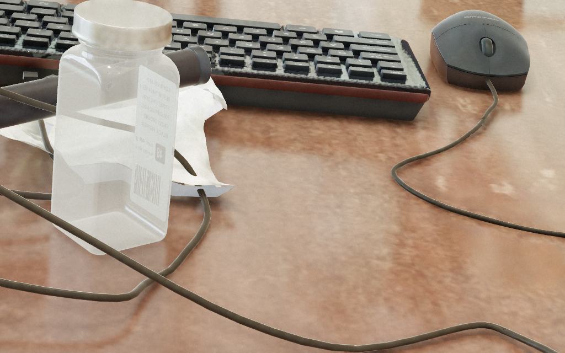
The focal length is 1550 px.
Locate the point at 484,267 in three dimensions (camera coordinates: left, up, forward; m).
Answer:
(-0.096, -0.044, 0.737)

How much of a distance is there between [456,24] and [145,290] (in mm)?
395

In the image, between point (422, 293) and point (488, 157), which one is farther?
point (488, 157)

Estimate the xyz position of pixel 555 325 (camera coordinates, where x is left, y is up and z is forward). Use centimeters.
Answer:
(-12.2, -6.6, 69.0)

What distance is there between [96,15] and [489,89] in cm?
36.1

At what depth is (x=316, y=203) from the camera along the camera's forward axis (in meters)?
0.785

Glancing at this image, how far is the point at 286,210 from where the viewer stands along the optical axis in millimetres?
774

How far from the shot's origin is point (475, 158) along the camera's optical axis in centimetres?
86.6

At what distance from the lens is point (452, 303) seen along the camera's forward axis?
2.292 feet

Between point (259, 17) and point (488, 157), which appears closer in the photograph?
point (488, 157)

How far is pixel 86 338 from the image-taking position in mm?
635

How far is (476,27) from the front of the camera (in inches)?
39.18

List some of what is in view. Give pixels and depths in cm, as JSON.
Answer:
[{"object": "mouse cable", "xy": [494, 104], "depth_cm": 93.5}, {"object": "black computer mouse", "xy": [488, 53], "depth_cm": 97.6}, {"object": "dark cable", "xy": [18, 197], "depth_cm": 63.4}]

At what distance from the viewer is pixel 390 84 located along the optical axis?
89.3 cm

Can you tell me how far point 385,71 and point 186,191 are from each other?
7.43 inches

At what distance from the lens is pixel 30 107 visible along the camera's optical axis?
2.412 feet

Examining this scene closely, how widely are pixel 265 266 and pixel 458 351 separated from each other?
4.12 inches
